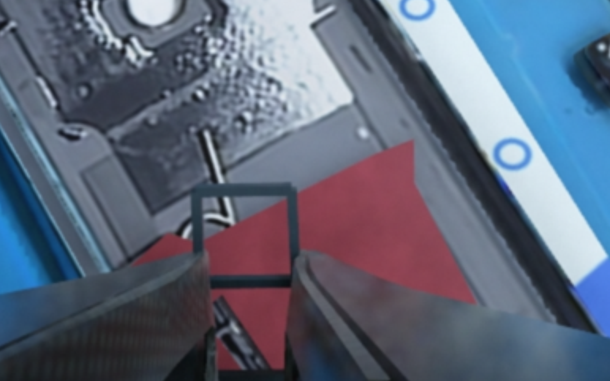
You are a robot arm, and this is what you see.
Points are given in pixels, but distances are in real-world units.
Determine the distance from the spot at pixel (531, 171) to the spot at pixel (323, 149).
43mm.

If I'm looking through this camera, how far away is the spot at pixel (323, 149)?
116mm.

What's the distance to the spot at pixel (462, 158) from the camera position?
118mm.

Need the farther of the spot at pixel (185, 369) and the spot at pixel (531, 171) from the camera.
The spot at pixel (531, 171).

What's the camera's distance to the spot at pixel (203, 122)?
114mm.

